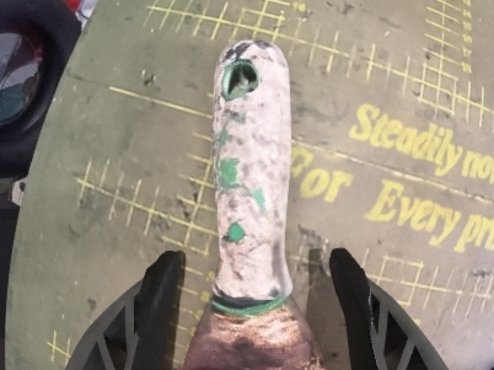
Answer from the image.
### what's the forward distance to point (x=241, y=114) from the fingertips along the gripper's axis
roughly 0.044 metres

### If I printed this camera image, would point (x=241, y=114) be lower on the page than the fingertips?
no

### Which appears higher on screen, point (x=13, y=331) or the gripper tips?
the gripper tips

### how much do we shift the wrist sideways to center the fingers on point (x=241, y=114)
left: 0.006 metres

